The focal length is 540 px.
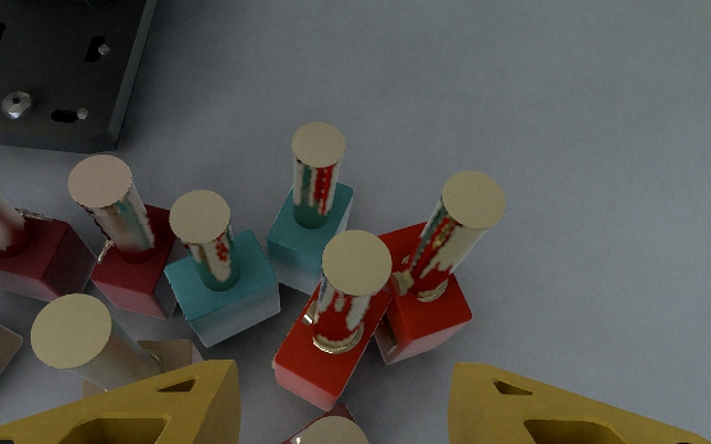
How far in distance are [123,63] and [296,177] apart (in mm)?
115

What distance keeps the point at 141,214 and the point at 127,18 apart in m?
0.122

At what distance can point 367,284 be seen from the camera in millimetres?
114

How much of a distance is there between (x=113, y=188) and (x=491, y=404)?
0.365ft

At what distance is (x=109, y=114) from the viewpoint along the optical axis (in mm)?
212

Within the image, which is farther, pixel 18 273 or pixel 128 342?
pixel 18 273

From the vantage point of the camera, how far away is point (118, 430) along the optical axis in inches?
2.66

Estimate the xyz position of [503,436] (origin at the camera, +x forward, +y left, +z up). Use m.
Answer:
(0.063, -0.017, -0.025)

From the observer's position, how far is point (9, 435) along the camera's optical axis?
61 millimetres

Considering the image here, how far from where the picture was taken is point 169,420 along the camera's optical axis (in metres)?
0.066

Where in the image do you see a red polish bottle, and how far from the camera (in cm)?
[301,357], 15.7 cm

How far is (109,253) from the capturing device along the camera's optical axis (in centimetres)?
17.6

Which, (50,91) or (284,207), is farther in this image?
(50,91)

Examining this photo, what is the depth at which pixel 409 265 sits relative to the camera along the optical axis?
16.1 centimetres

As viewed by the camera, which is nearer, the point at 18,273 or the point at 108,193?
the point at 108,193

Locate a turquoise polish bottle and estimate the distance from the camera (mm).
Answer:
(238,315), 182 mm

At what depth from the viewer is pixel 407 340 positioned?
168mm

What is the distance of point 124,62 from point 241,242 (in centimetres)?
10.5

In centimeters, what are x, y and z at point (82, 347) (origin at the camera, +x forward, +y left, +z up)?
(10.5, 5.3, -2.5)
